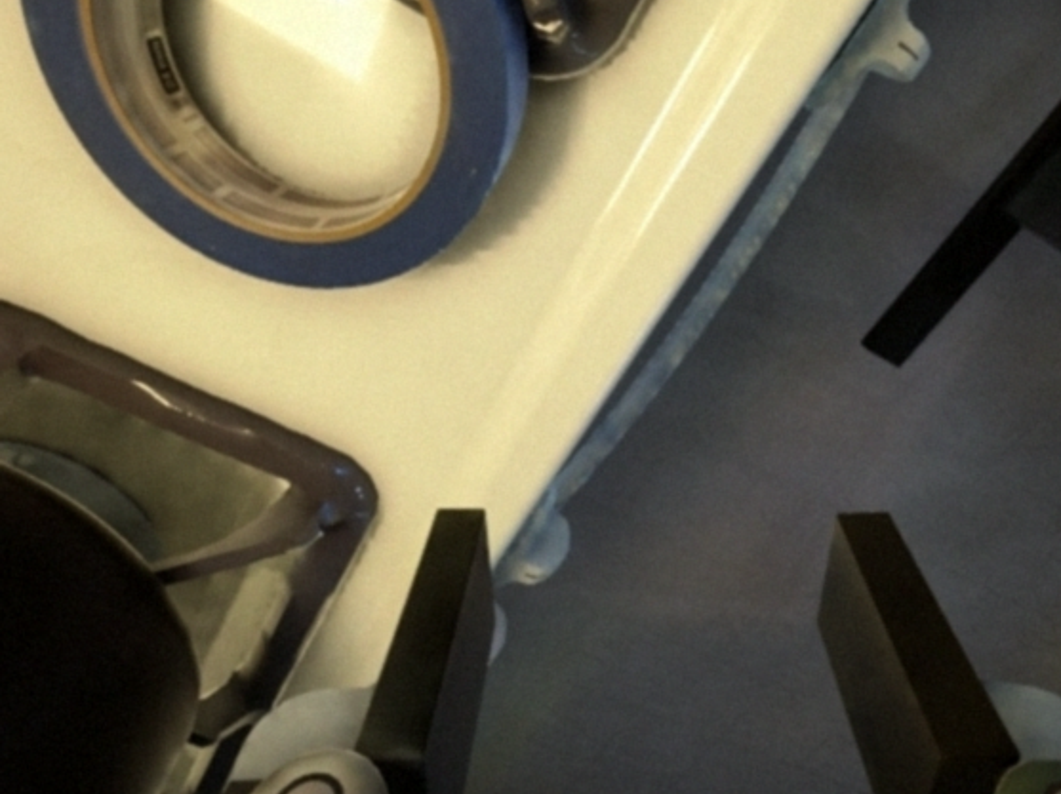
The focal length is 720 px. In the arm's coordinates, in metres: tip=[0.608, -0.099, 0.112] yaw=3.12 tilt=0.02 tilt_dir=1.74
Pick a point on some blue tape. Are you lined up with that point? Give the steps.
Blue tape: at (126, 119)
Where the gripper would land: (632, 281)
Error right in the picture ~ -0.119 m
Error up in the picture ~ 0.046 m
Picture right, in the arm's axes = (cos(yaw), sin(yaw)) = (cos(3.12), sin(3.12)) = (-1.000, 0.022)
Picture up, in the arm's axes = (-sin(yaw), cos(yaw)) = (-0.022, -1.000)
Move = error right * picture right + error up * picture up = -0.119 * (-1.000, 0.022) + 0.046 * (-0.022, -1.000) = (0.118, -0.049) m
Goal = tip + move = (0.608, -0.099) + (0.118, -0.049) = (0.726, -0.148) m
Length of the move = sqrt(0.118**2 + (-0.049)**2) = 0.128 m
Lined up (within 0.02 m)? 0.128 >= 0.02, so no
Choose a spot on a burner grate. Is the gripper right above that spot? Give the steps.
Burner grate: at (46, 349)
Where the gripper would land: (632, 281)
Error right in the picture ~ -0.177 m
Error up in the picture ~ -0.023 m
Picture right, in the arm's axes = (cos(yaw), sin(yaw)) = (cos(3.12), sin(3.12)) = (-1.000, 0.022)
Picture up, in the arm's axes = (-sin(yaw), cos(yaw)) = (-0.022, -1.000)
Move = error right * picture right + error up * picture up = -0.177 * (-1.000, 0.022) + (-0.023) * (-0.022, -1.000) = (0.178, 0.019) m
Goal = tip + move = (0.608, -0.099) + (0.178, 0.019) = (0.786, -0.080) m
Length of the move = sqrt(0.178**2 + 0.019**2) = 0.179 m
Lined up (within 0.02 m)? 0.179 >= 0.02, so no
